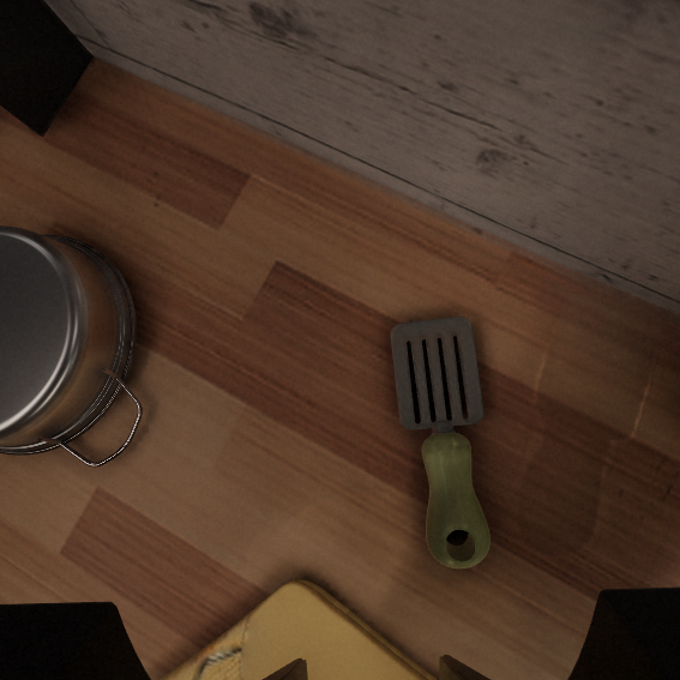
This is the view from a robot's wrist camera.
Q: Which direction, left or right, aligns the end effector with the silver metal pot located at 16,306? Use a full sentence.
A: The silver metal pot is positioned to the gripper's left.
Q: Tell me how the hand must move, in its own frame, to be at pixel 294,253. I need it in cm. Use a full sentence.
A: Move the gripper 3.4 centimeters to the left, 11.4 centimeters up and 9.8 centimeters forward.
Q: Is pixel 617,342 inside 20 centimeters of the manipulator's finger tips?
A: Yes.
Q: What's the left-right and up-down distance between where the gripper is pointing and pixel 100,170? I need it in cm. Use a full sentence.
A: For a straight-on approach to pixel 100,170, shift the end effector 12.7 centimeters to the left and 15.1 centimeters up.
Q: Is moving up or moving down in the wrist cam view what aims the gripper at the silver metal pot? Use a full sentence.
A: For the jaws to point directly at the silver metal pot, the camera frame direction is up.
